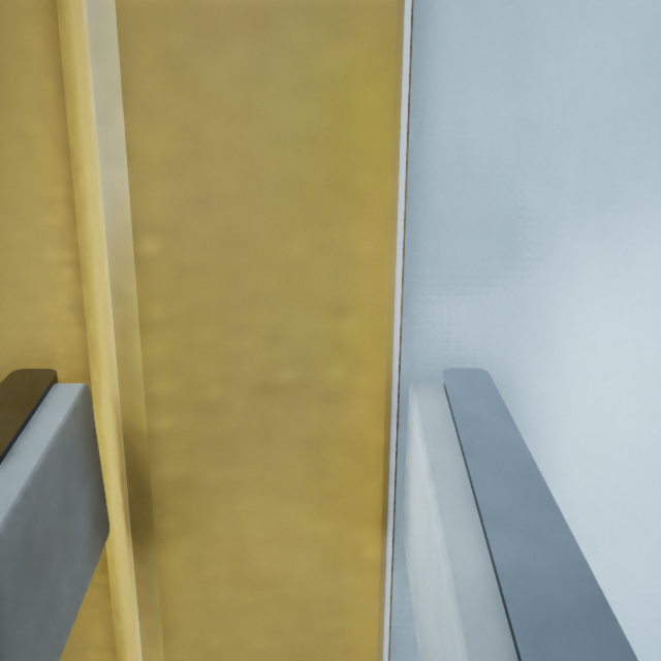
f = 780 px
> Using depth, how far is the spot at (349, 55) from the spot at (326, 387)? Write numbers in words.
twenty-eight millimetres
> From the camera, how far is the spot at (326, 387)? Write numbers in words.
seventy-one millimetres
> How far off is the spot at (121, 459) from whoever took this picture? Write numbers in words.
seventy-six millimetres
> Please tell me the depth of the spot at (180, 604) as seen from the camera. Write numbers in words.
seventy-five millimetres
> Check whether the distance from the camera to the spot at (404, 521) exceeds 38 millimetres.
yes
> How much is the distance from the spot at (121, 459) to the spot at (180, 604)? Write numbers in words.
fifteen millimetres
